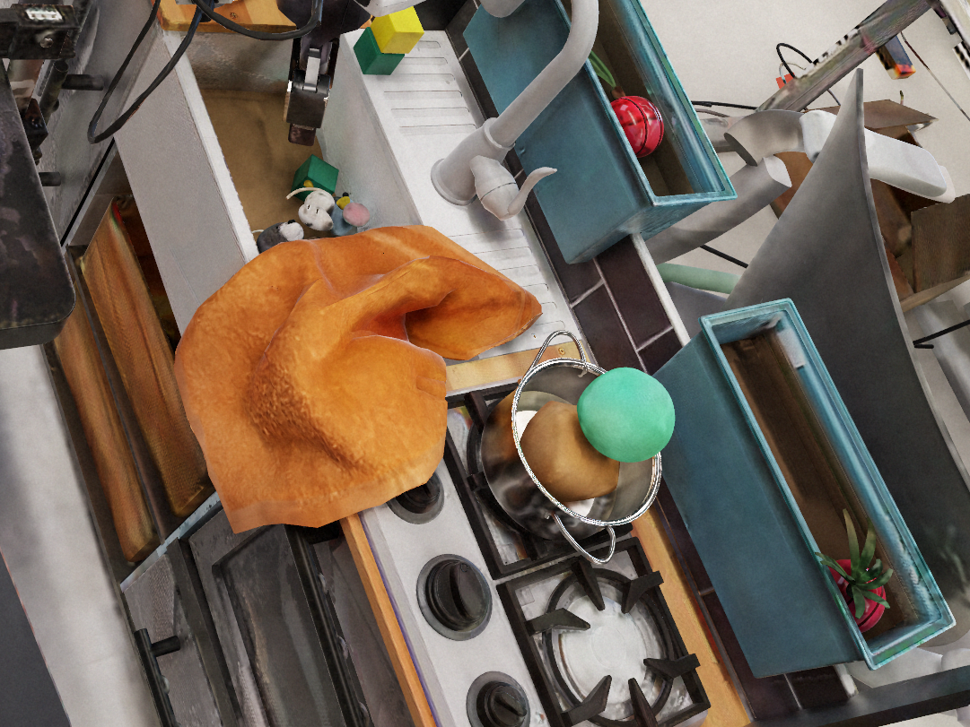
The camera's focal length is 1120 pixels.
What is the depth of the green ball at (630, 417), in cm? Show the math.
True span ≈ 6.5 cm
Edge pixels: (593, 380), (662, 449)
Span in the image = √((662 − 593)² + (449 − 380)²) = 98 px
Distance from the camera = focal length × true span ÷ span in the image = 1120 × 6.5 ÷ 98 = 74.3 cm
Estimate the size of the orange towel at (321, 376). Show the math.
True span ≈ 29.7 cm
Edge pixels: (190, 426), (535, 296)
Span in the image = √((535 − 190)² + (426 − 296)²) = 369 px
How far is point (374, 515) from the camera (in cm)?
77.2
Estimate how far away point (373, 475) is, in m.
0.766
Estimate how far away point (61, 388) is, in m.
1.259
